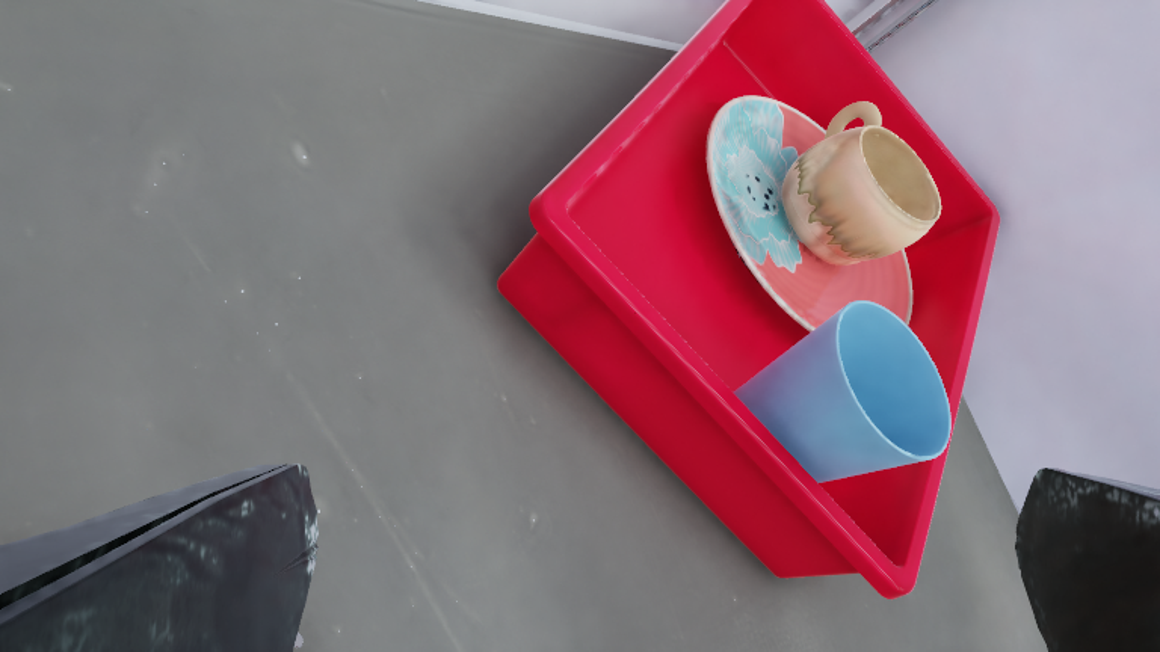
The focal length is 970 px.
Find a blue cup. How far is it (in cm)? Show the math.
Location: (893, 412)
Edge pixels: (805, 338), (902, 464)
Apparent size = √((902 - 805)² + (464 - 338)²) = 159 px
Physical size ≈ 8.1 cm
Depth = focal length · physical size / apparent size = 970 · 8.1 / 159 = 49.4 cm
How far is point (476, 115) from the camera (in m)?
0.61
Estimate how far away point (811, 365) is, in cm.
50.1
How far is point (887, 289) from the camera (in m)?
0.77
